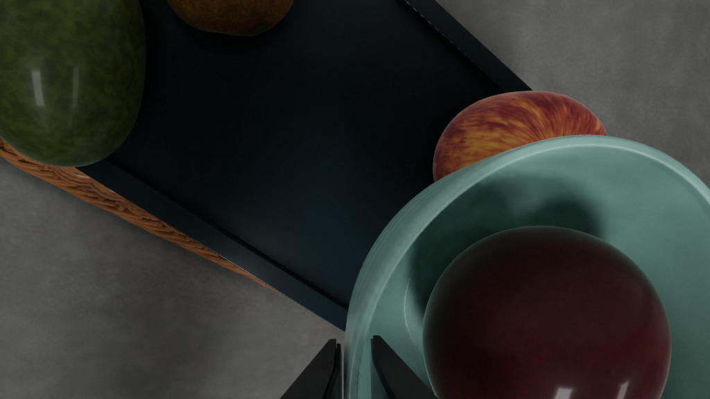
the surface at <637, 240> distance to camera: 6.2 inches
the surface at <32, 313> camera range: 11.1 inches
the surface at <188, 294> behind the surface at <243, 113> (depth): 3.0 inches
est. distance the surface at <697, 161> to the surface at <254, 195>: 14.4 inches
the surface at <280, 200> or the surface at <697, 161> farther away: The surface at <697, 161>
range to the surface at <254, 195>: 9.2 inches
